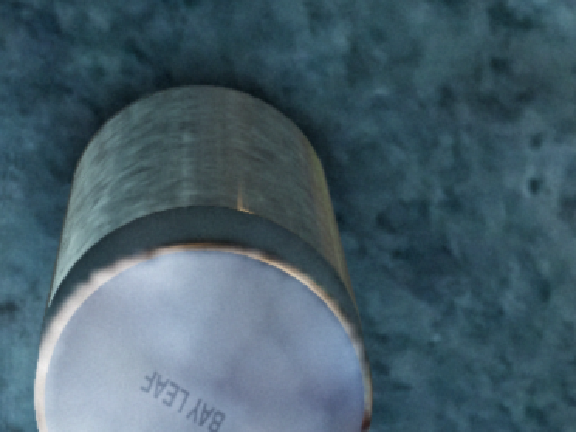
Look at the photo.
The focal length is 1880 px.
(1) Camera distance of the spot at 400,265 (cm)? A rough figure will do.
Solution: 34 cm
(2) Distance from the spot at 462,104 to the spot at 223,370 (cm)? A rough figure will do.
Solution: 10 cm
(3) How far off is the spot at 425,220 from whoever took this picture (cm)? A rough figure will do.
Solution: 33 cm
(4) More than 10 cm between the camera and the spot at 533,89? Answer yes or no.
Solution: yes
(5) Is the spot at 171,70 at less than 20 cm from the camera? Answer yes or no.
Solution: no
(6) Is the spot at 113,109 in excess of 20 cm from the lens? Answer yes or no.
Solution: yes
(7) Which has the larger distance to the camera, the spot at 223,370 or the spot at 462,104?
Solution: the spot at 462,104
